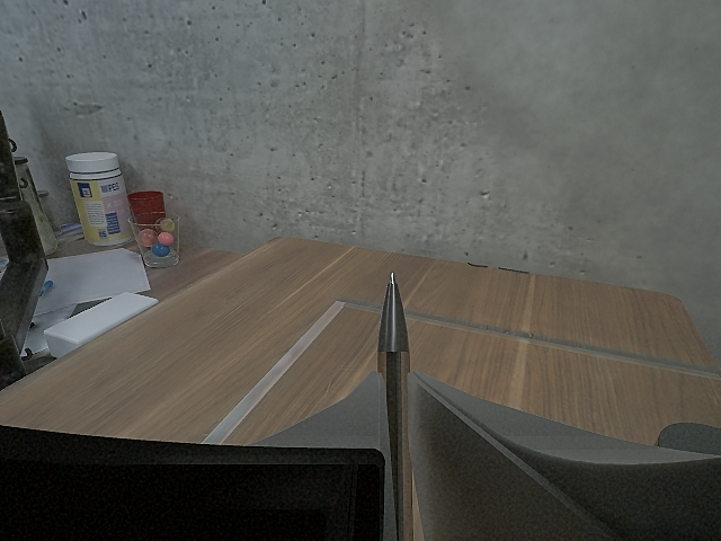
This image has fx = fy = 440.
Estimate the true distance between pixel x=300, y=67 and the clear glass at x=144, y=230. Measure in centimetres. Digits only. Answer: 45
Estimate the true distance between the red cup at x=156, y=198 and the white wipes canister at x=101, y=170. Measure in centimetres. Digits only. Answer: 15
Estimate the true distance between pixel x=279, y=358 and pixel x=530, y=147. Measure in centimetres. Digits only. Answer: 51
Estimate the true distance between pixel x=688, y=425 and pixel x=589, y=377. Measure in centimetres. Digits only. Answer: 36
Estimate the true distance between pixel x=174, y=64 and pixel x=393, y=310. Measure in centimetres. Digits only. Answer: 100
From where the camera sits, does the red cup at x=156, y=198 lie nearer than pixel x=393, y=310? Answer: No.
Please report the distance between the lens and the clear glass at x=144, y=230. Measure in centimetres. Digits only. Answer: 89
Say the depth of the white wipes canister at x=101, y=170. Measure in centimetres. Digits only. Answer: 99
